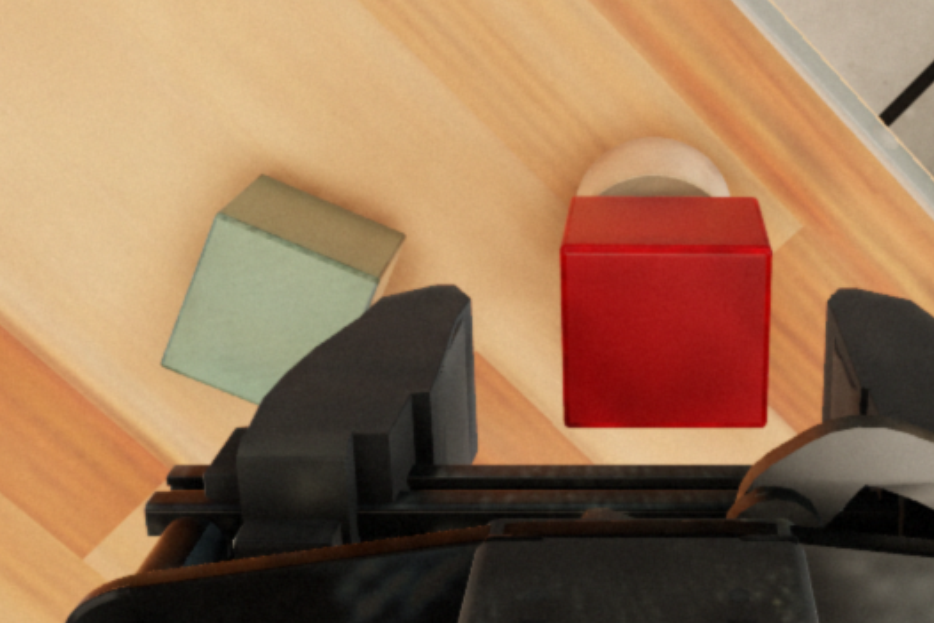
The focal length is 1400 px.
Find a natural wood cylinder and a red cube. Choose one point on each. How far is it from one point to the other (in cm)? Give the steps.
Natural wood cylinder: pixel (664, 164), depth ~ 23.2 cm
Red cube: pixel (663, 320), depth ~ 20.2 cm
Difference in the image plane ~ 2.5 cm
Depth difference = 23.2 - 20.2 = 3.0 cm
Straight-line distance = sqrt(difference in the image plane**2 + depth difference**2) = sqrt(2.5**2 + 3.0**2) = 3.9 cm
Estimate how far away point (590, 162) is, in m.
0.254
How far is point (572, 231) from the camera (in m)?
0.205
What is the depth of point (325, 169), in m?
0.254
